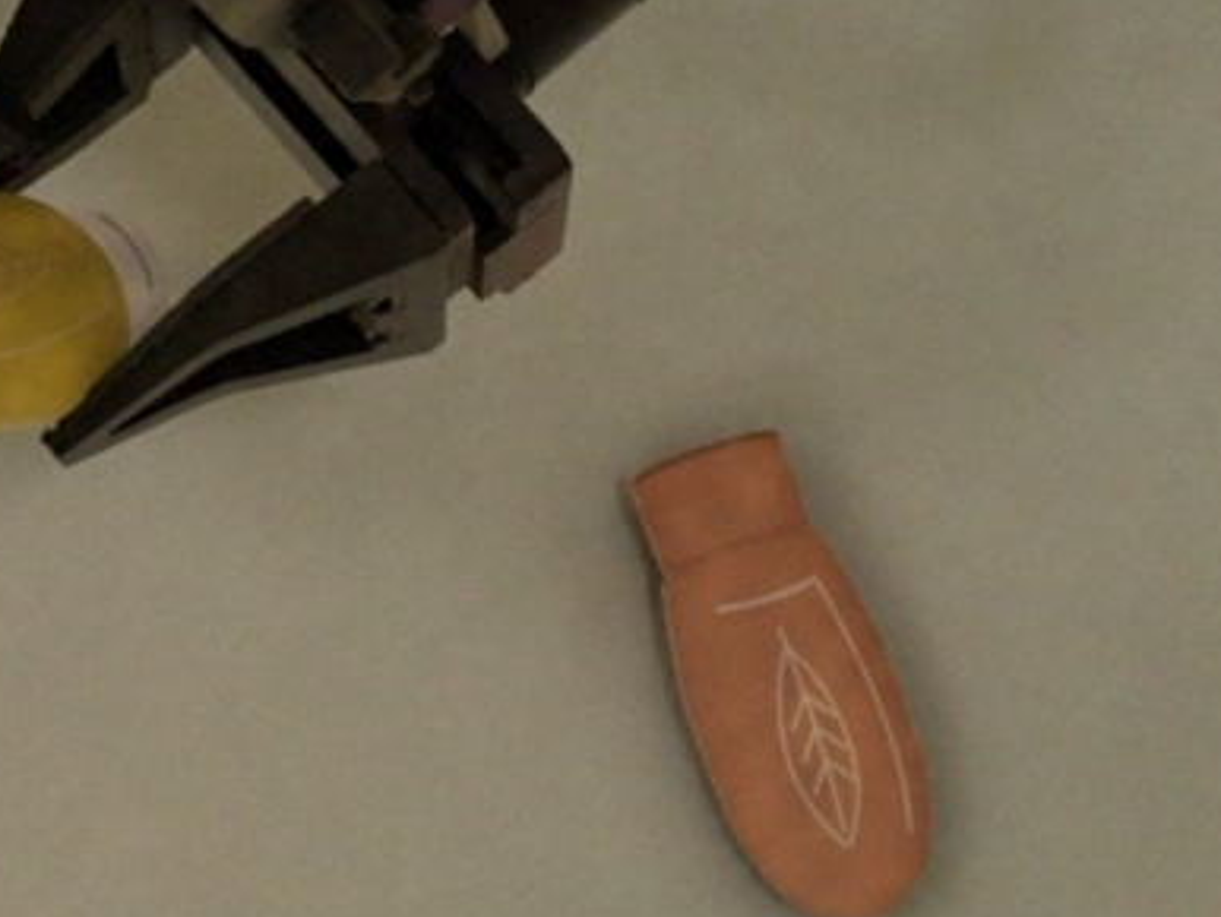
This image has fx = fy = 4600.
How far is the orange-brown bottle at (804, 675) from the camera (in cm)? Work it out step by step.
Real span ≈ 4.4 cm
Endpoints: (689, 719), (885, 646)
Span in the image = √((885 - 689)² + (719 - 646)²) = 209 px
Depth = focal length · real span / span in the image = 4600 · 4.4 / 209 = 96.8 cm
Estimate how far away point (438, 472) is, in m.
0.988
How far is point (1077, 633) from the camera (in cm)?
98.3
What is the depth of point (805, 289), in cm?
100.3
